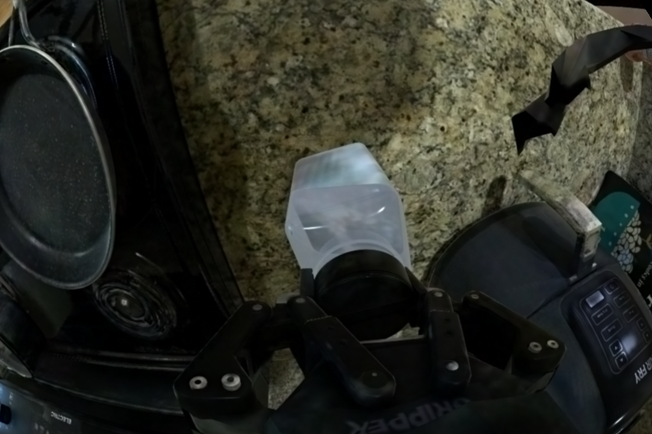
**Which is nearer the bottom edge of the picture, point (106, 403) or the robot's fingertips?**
Point (106, 403)

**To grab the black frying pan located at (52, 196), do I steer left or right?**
Left

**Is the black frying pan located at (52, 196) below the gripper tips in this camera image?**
No

